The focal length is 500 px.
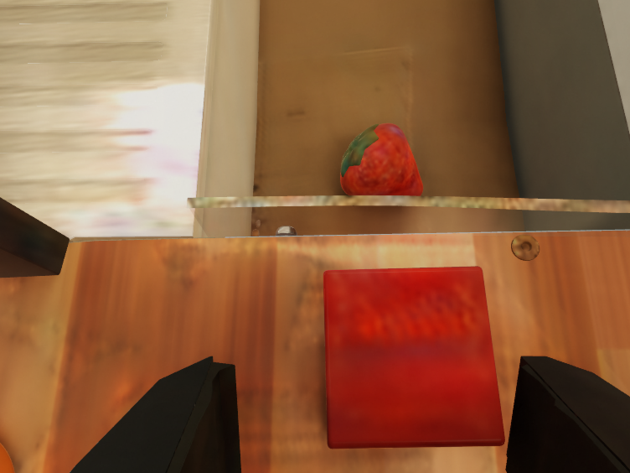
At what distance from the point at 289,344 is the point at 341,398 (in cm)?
6.5

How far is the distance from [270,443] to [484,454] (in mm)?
58

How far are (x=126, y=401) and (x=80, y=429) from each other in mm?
14

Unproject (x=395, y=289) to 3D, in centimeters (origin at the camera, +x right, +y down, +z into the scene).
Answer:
(1.4, 0.9, 8.9)

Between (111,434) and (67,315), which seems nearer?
(111,434)

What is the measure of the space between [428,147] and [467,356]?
0.731ft

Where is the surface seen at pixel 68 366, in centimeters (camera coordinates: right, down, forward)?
(-7.1, 3.8, 14.6)

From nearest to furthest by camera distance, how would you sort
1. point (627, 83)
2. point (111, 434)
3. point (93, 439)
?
point (111, 434)
point (93, 439)
point (627, 83)

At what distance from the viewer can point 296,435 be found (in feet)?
0.453

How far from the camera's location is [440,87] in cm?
30.3

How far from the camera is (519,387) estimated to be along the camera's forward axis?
8.6 centimetres

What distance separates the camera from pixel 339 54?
1.018ft

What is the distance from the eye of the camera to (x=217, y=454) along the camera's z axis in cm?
8.0

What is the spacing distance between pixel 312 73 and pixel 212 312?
0.201 m

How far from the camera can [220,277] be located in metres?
0.154

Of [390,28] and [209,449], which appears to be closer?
[209,449]

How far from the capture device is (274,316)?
149 mm

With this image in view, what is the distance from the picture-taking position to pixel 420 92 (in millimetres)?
302

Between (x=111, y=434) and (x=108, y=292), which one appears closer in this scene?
(x=111, y=434)

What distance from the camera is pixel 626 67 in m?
0.188

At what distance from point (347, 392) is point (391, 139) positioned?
176 millimetres

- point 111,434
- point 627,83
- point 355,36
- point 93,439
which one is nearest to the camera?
point 111,434

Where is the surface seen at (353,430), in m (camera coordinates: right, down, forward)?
(0.006, 0.031, 0.081)
